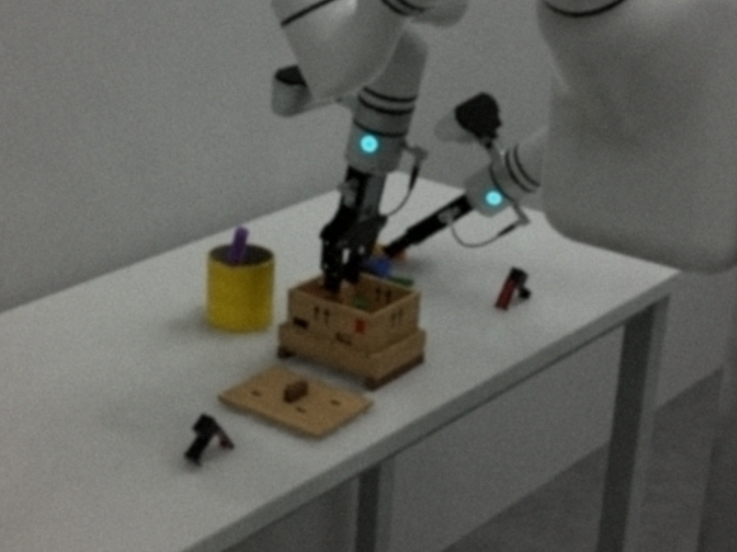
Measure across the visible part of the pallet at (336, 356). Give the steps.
Physical span ≈ 15.8 cm
Edges: (276, 354), (424, 361)
Span in the image = √((424 - 276)² + (361 - 354)²) = 148 px
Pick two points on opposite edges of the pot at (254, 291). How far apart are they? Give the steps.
Physical span ≈ 7.5 cm
Edges: (207, 287), (274, 289)
Span in the image = √((274 - 207)² + (289 - 287)²) = 67 px
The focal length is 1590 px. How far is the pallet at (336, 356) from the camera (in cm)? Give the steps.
Distance = focal length · physical span / span in the image = 1590 · 15.8 / 148 = 169.7 cm
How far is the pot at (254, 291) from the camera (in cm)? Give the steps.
Distance = focal length · physical span / span in the image = 1590 · 7.5 / 67 = 178.0 cm
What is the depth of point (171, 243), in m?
2.002
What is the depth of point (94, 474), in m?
1.460
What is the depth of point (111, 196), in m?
1.898
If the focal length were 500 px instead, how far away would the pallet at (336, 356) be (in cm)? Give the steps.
Distance = focal length · physical span / span in the image = 500 · 15.8 / 148 = 53.4 cm
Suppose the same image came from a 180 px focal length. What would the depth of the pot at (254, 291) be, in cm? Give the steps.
Distance = focal length · physical span / span in the image = 180 · 7.5 / 67 = 20.1 cm
